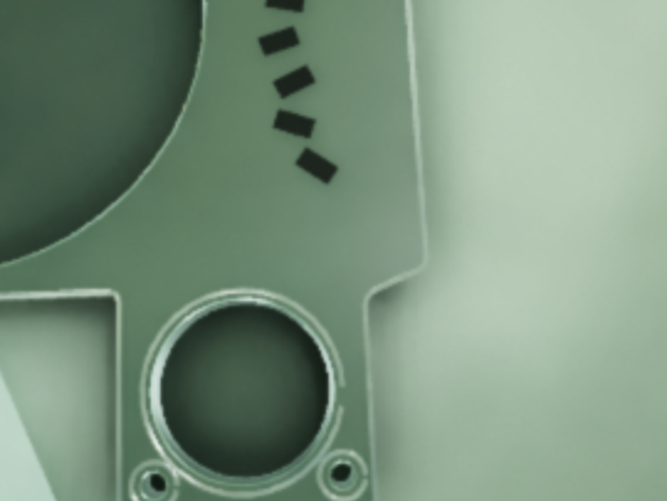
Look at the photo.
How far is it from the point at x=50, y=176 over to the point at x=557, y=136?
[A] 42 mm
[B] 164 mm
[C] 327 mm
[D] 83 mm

[D] 83 mm

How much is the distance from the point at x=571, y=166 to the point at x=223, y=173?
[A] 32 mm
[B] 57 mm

[B] 57 mm

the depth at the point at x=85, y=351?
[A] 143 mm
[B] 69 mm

[A] 143 mm

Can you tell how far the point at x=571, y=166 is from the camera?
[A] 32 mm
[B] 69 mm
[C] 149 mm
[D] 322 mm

[C] 149 mm

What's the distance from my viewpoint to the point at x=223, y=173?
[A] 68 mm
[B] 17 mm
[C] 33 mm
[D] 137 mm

[D] 137 mm

